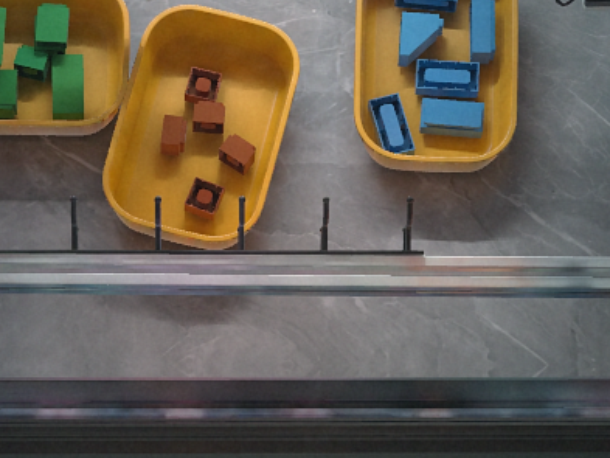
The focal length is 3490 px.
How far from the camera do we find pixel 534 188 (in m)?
3.575

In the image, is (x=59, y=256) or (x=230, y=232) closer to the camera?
(x=59, y=256)

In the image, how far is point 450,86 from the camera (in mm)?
3593

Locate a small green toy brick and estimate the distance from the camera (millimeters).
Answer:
(27, 69), 3572 millimeters

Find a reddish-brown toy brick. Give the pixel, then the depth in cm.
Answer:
[233,149], 354.0 cm

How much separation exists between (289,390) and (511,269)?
0.452m

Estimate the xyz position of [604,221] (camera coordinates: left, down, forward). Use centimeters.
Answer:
(-30.5, -0.8, 356.6)

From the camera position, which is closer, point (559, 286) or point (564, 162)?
point (559, 286)

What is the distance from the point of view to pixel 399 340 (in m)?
3.516

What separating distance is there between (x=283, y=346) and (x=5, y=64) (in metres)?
0.416

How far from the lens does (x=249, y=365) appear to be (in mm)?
3502

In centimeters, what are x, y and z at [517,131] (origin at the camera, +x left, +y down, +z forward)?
(-21.9, -10.1, 359.5)

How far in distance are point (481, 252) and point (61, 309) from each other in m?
0.431

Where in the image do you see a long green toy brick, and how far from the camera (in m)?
(72,84), 3.565 m

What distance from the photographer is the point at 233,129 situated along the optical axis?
3581 millimetres

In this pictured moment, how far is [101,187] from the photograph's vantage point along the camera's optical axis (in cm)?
355.8

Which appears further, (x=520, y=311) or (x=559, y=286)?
(x=520, y=311)

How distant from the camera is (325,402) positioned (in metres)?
3.521

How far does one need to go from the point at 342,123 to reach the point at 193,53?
0.561ft

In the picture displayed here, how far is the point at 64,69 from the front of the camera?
11.715 ft
